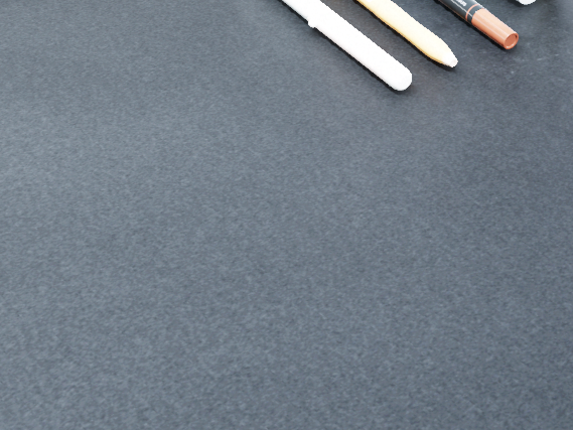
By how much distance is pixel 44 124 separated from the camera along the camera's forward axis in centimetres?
58.0

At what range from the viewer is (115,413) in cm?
45.1

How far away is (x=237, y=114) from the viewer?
23.21 inches

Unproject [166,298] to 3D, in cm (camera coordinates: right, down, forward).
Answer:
(-4.6, 3.2, 49.6)

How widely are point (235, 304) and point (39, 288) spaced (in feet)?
0.248

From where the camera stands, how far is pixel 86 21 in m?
0.648

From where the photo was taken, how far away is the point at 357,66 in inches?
24.47

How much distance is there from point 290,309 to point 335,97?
143 millimetres

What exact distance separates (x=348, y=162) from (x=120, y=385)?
158 mm

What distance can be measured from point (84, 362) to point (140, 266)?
0.178 ft

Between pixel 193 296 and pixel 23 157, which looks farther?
pixel 23 157

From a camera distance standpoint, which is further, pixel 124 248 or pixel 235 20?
pixel 235 20

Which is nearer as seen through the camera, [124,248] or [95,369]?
[95,369]

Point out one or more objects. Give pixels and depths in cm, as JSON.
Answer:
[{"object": "brown cylinder", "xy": [511, 37], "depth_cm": 63.2}]

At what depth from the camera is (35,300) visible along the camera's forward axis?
0.493m

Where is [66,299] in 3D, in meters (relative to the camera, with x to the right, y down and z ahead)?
(-0.084, 0.032, 0.494)

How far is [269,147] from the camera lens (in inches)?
22.47

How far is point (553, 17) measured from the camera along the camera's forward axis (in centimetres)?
66.0
